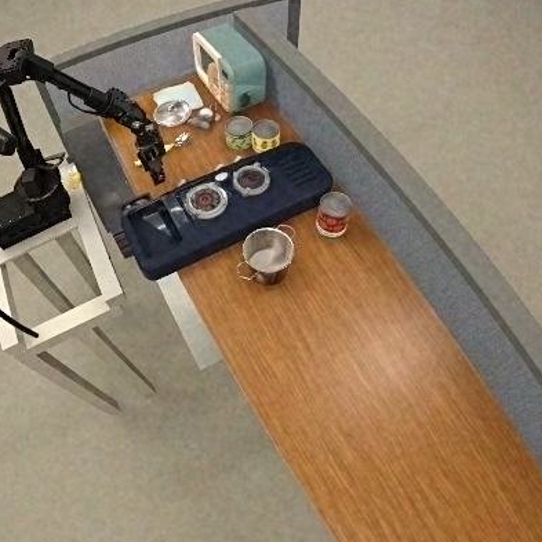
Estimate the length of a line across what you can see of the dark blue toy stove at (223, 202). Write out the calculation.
Real size ≈ 43.4 cm
Edge pixels: (129, 246), (319, 159)
Size in pixels = sqrt((319 - 129)^2 + (246 - 159)^2) = 209 px
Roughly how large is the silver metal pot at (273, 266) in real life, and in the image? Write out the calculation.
Real size ≈ 10.7 cm
Edge pixels: (258, 284), (274, 229)
Size in pixels = sqrt((274 - 258)^2 + (284 - 229)^2) = 57 px
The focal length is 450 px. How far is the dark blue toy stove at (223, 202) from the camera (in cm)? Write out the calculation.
Depth = focal length * real size / size in pixels = 450 * 43.4 / 209 = 93.4 cm
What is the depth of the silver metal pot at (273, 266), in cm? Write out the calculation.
Depth = focal length * real size / size in pixels = 450 * 10.7 / 57 = 84.5 cm
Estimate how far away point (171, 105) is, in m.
1.075
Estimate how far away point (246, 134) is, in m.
0.990
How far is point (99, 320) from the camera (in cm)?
87.9
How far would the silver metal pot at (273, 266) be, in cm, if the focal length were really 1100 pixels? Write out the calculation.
Depth = focal length * real size / size in pixels = 1100 * 10.7 / 57 = 206.5 cm
